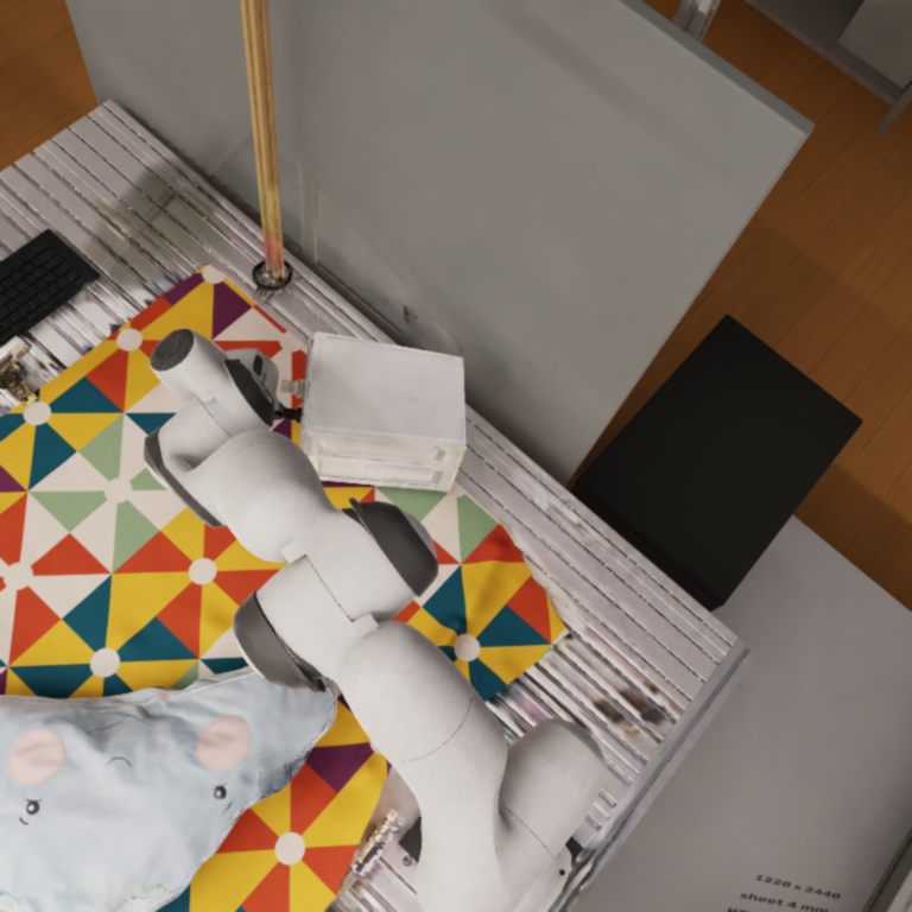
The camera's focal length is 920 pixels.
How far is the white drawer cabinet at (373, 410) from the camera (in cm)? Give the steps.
Physical size ≈ 24.2 cm
Endpoints: (301, 404), (465, 419)
Size in the image = sqrt((465 - 301)^2 + (419 - 404)^2) = 165 px
Distance from the camera = focal length * physical size / size in the image = 920 * 24.2 / 165 = 134.9 cm
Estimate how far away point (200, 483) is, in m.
1.03
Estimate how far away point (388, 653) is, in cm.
84.9
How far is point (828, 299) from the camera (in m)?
2.71
